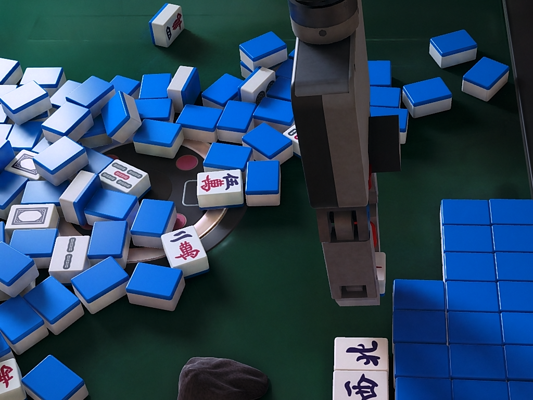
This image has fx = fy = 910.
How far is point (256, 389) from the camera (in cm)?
76.6
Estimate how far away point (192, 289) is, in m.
0.859
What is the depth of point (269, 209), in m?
0.925
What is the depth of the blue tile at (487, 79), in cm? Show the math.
Physical span ≈ 4.4 cm
Endpoints: (467, 71), (502, 86)
Span in the image = √((502 - 467)² + (86 - 71)²) = 38 px
Distance = focal length · physical span / span in the image = 910 · 4.4 / 38 = 105.4 cm
